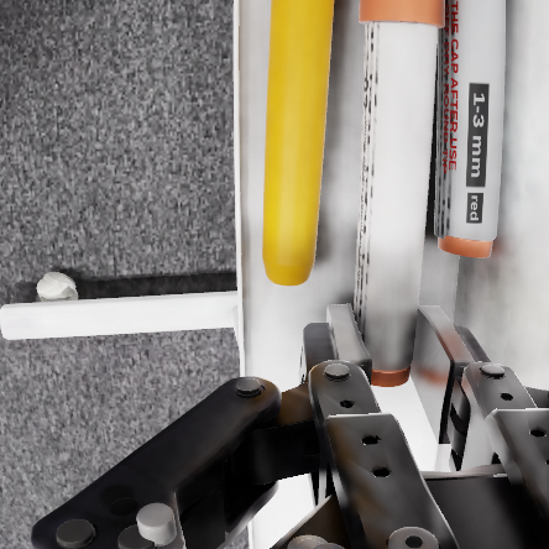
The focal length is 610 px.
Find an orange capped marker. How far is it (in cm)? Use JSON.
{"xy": [408, 55], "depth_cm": 13.2}
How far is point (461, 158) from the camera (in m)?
0.148
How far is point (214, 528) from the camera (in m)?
0.098
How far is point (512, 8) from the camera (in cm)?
14.0
